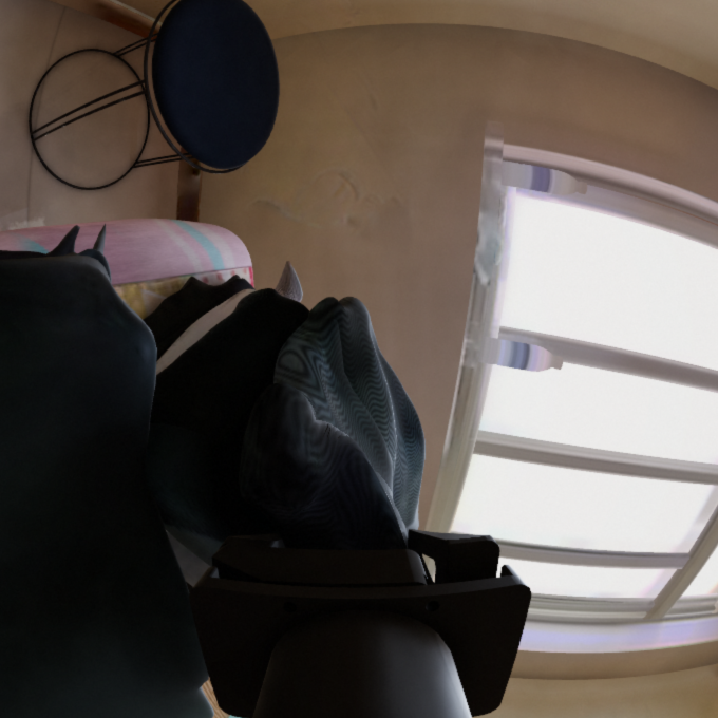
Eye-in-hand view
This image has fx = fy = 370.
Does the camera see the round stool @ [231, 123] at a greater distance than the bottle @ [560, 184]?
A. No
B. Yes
A.
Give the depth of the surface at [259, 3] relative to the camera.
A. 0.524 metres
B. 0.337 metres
A.
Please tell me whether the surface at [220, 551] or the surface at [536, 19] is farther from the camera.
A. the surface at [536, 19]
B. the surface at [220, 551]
A.
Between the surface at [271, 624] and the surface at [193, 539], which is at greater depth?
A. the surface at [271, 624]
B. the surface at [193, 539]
B.
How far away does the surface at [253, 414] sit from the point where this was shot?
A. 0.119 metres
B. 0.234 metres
A.
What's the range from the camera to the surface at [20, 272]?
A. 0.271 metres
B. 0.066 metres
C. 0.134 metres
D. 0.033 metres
B.
